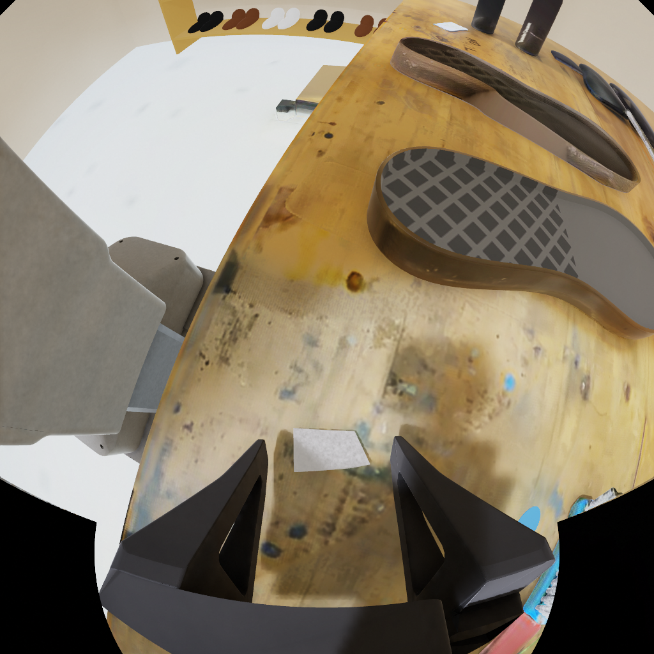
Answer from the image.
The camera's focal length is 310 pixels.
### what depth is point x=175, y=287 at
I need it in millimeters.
About 590 millimeters

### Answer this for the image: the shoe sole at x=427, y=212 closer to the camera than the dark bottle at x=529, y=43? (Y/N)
Y

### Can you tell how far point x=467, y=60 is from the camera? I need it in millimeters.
About 204 millimeters

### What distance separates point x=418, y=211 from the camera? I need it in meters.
About 0.141 meters

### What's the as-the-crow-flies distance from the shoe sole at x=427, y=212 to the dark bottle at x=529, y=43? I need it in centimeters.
About 44.7 centimeters

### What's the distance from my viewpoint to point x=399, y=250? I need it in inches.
About 5.7 inches

